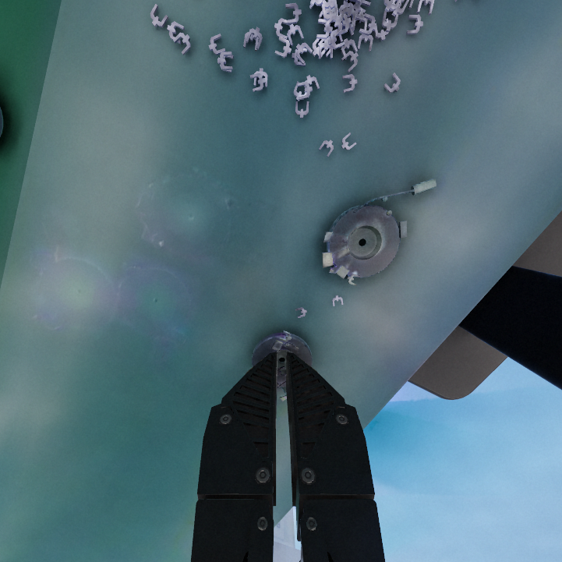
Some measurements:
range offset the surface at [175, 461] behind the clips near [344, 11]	8.4 centimeters.
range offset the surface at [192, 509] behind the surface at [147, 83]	9.3 centimeters.
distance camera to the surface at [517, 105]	12.0 centimeters.
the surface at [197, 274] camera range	14.2 centimeters.
